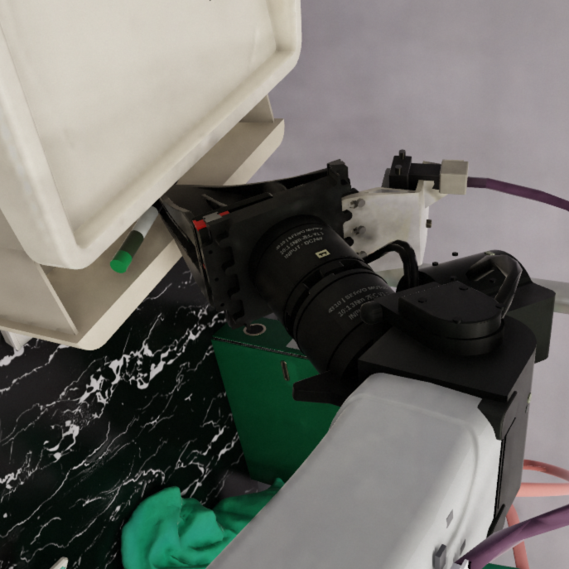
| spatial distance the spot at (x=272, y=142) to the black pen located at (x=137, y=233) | 166mm |
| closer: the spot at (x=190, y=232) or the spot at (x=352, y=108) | The spot at (x=190, y=232) |
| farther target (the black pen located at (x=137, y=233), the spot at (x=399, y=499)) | The black pen located at (x=137, y=233) |
